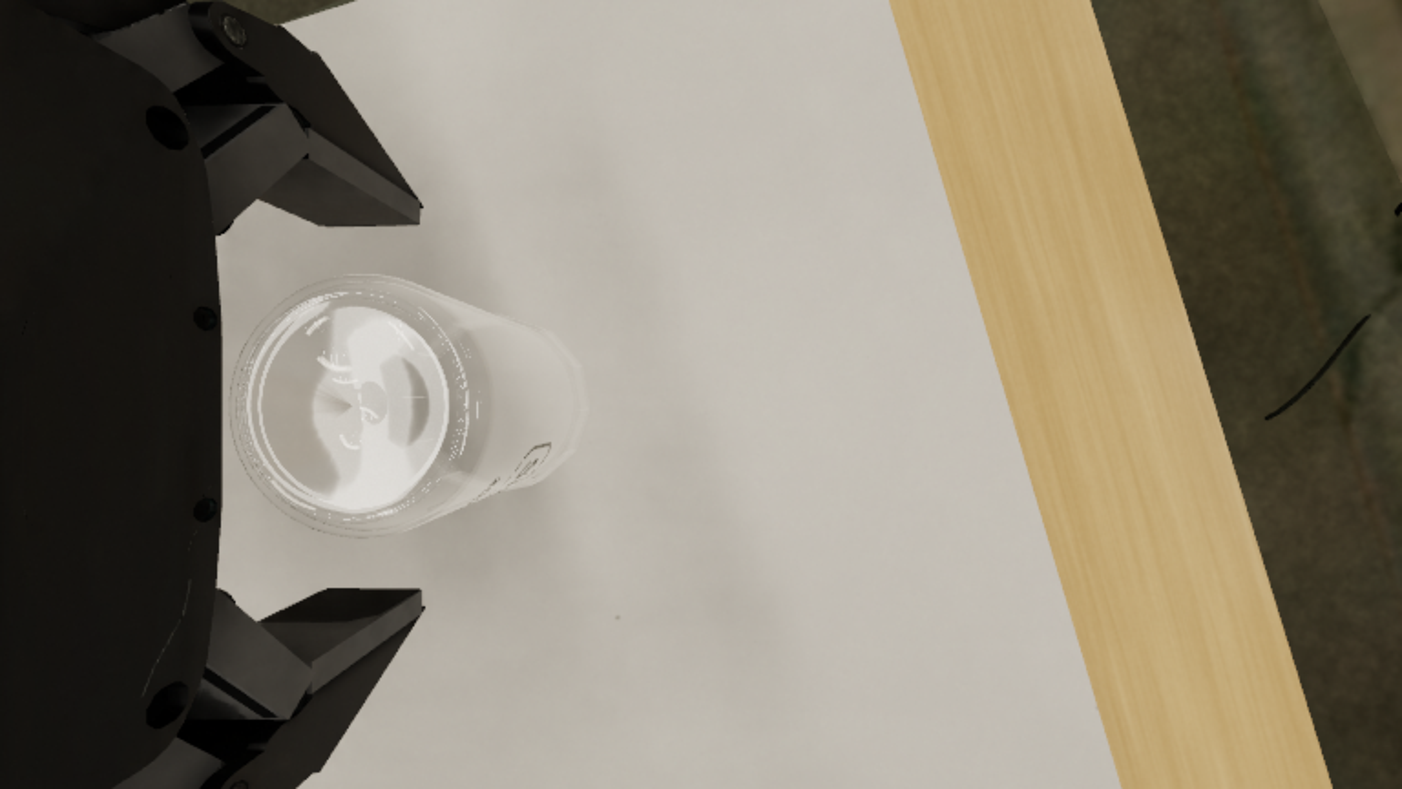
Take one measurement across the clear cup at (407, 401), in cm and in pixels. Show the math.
Real span ~ 6.7 cm
Edge pixels: (360, 538), (445, 296)
Span in pixels = sqrt((445 - 360)**2 + (538 - 296)**2) = 256 px
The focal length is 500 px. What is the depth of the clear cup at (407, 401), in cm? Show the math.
Distance = focal length * real span / span in pixels = 500 * 6.7 / 256 = 13.1 cm
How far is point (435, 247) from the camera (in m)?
0.230
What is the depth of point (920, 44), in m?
0.244
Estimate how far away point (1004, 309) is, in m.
0.242
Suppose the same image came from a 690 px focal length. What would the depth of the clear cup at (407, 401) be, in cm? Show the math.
Distance = focal length * real span / span in pixels = 690 * 6.7 / 256 = 18.1 cm
